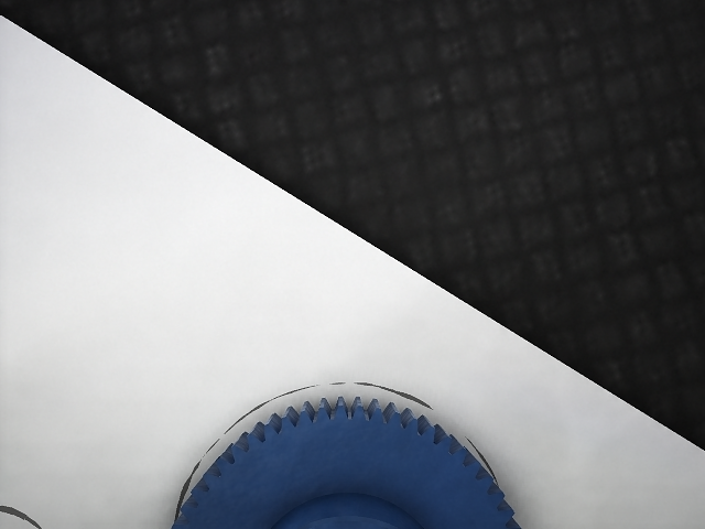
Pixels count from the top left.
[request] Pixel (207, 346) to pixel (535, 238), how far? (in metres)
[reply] approx. 0.068 m
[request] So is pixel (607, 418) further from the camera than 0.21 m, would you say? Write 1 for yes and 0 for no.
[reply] 0
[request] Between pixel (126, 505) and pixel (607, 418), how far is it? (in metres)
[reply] approx. 0.089 m
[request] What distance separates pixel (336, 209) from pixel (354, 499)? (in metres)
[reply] approx. 0.054 m
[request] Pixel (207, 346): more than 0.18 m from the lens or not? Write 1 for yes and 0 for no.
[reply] 0
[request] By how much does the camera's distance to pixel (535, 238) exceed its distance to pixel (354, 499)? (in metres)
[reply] approx. 0.025 m
